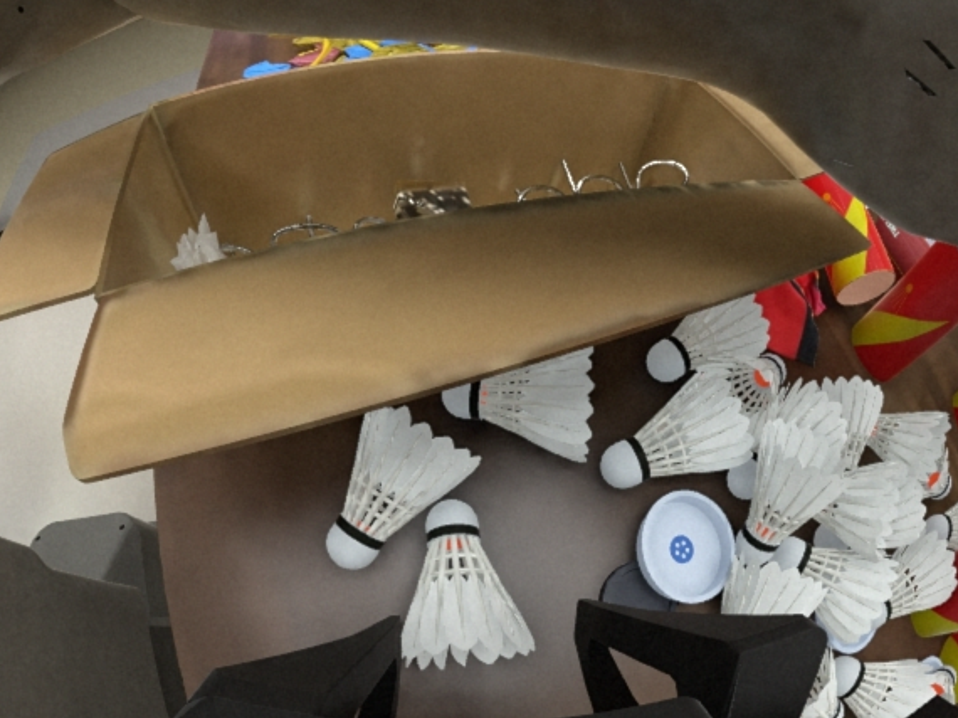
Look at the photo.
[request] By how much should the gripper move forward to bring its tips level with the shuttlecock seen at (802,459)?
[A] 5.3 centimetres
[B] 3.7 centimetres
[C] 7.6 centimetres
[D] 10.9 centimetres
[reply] C
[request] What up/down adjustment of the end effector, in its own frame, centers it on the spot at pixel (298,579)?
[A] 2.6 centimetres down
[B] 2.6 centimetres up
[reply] A
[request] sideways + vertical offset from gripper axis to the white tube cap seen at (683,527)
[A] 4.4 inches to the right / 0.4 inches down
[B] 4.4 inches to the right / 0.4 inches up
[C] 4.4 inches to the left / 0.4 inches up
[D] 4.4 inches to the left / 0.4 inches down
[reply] A
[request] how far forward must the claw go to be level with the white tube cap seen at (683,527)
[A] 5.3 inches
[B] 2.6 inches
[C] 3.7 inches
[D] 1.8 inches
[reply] C
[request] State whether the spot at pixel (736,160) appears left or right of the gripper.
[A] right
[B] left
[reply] A
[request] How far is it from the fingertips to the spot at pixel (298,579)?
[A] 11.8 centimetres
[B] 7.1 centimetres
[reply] A
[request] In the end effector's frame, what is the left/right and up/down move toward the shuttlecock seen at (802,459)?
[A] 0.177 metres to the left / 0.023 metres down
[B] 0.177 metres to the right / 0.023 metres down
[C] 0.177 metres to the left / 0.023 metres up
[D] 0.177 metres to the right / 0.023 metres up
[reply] D
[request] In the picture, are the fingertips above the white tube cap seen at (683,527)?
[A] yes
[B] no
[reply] B
